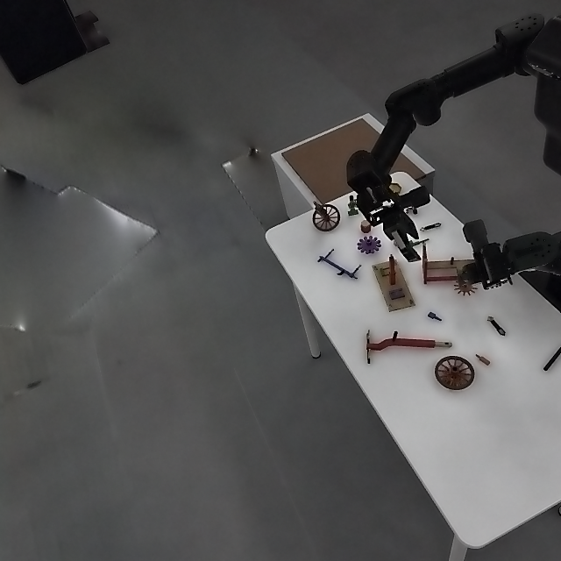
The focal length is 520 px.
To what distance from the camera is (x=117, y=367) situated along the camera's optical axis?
2.63m

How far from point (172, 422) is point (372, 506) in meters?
0.96

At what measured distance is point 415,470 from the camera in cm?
125.6

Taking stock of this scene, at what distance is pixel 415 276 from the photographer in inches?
64.51

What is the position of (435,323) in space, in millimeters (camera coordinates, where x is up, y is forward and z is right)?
(-124, 1514, 452)

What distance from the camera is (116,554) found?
2.04m

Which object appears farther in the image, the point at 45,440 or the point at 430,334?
the point at 45,440

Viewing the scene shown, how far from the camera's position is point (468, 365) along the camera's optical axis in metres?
1.38

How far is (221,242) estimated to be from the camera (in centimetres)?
308.6

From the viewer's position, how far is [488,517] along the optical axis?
1159 mm

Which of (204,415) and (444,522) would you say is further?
(204,415)

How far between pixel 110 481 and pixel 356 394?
113.1 centimetres

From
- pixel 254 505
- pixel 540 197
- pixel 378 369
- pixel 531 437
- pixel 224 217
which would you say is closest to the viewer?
pixel 531 437

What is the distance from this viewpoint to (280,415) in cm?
228.2

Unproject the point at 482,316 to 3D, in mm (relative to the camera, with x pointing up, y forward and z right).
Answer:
(-103, 1499, 585)

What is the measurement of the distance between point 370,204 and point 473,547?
0.85 meters

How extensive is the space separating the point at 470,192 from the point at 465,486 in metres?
2.09
